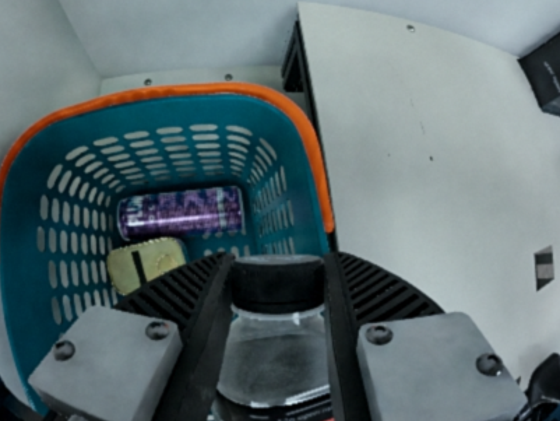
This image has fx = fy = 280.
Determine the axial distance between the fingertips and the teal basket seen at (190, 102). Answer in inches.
roughly 4.2 in
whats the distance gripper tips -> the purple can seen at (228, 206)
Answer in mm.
roughly 206 mm
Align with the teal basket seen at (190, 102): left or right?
left
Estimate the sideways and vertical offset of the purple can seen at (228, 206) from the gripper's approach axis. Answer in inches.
2.9 in left, then 1.4 in down
